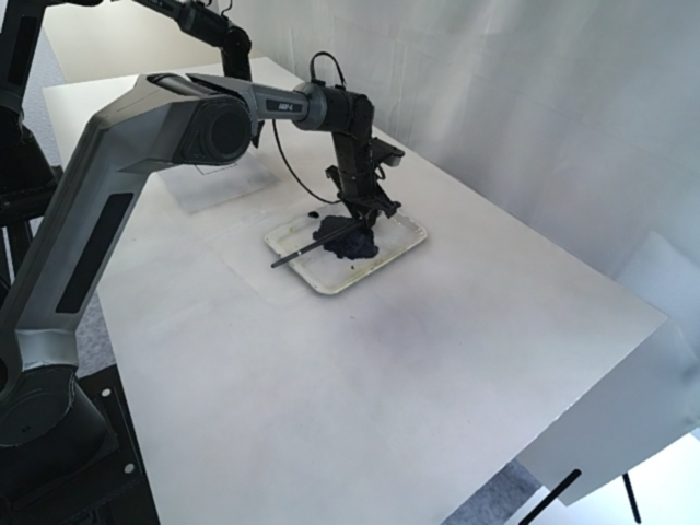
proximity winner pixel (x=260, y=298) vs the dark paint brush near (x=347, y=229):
Pixel (x=260, y=298).
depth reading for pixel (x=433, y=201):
0.82 m.
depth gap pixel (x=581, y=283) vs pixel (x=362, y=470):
0.23 m.
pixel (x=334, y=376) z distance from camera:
0.51 m.
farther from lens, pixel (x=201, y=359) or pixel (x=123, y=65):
Pixel (x=123, y=65).
